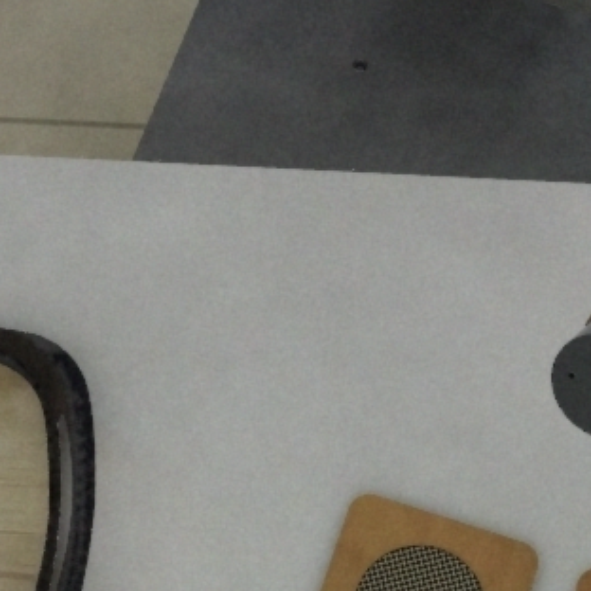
| the spot at pixel [82, 21] distance to camera (metres) | 4.27 |
| estimated 3D distance, the spot at pixel [139, 179] to the spot at pixel [402, 250] (metres) | 0.21 |
| depth at the spot at pixel [391, 61] (metres) | 3.83 |
| distance from camera to the spot at pixel [402, 250] (metres) | 3.42 |
| nearer to lens (the spot at pixel [42, 99] / the spot at pixel [124, 214]) | spot at pixel [124, 214] |
